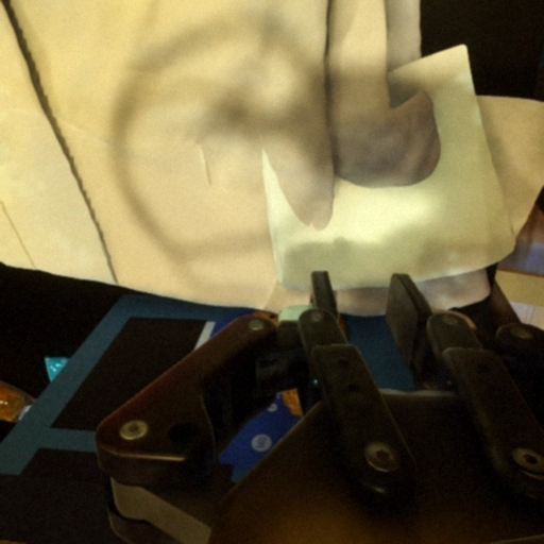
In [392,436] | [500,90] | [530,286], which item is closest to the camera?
[392,436]

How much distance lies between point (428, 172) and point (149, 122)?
0.470ft

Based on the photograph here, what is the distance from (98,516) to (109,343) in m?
0.11

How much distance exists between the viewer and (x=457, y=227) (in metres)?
0.20

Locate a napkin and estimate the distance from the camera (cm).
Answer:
(487, 165), 20.2 cm

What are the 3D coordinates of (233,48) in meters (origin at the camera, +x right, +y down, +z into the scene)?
(-0.017, -0.101, 0.188)

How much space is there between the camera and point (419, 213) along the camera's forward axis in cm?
21.0

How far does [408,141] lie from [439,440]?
0.15m

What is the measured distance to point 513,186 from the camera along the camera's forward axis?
22.2 cm

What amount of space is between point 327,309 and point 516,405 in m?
0.06

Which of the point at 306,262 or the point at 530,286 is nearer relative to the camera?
the point at 306,262

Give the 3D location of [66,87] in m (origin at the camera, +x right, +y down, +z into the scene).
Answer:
(-0.104, -0.093, 0.211)

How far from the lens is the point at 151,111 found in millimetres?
211

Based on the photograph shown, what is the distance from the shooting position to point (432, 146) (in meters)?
0.20

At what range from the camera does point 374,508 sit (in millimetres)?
68

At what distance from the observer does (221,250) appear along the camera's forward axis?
253mm

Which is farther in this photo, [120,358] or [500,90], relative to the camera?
[120,358]

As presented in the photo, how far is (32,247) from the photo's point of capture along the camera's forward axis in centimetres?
27.4
